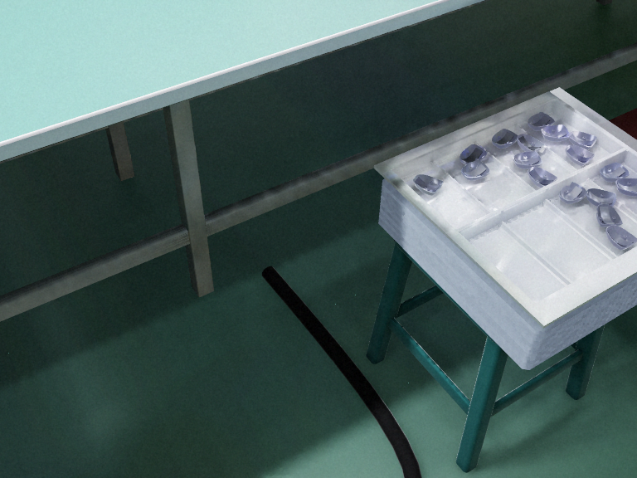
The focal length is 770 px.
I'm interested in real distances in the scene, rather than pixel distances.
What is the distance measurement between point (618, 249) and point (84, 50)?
792mm

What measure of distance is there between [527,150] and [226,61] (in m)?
0.573

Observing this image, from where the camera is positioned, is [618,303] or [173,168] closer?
[618,303]

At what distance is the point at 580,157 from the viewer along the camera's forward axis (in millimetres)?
1273

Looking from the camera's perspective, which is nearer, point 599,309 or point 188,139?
point 599,309

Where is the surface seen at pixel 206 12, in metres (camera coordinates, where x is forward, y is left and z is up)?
(1.020, 0.148, 0.299)

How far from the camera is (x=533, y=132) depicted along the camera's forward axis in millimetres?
1328

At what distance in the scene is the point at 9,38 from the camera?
0.969m

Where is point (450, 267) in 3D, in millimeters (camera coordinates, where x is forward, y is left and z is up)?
(1161, -199, -43)

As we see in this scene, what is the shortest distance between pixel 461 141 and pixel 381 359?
1.631ft

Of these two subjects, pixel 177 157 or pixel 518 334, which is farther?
pixel 177 157

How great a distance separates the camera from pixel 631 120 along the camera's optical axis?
1608 mm

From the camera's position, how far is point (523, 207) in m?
1.178

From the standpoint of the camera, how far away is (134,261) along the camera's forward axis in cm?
149.4

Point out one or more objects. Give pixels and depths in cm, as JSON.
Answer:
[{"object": "dark plastic shell", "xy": [427, 182], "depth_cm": 122.7}, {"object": "green stool", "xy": [483, 399], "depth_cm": 125.1}, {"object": "translucent curved shell", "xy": [616, 174], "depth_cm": 124.2}]

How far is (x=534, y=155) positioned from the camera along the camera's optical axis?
1.268 meters

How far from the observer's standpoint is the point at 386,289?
4.577 ft

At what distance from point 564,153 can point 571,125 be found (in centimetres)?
7.9
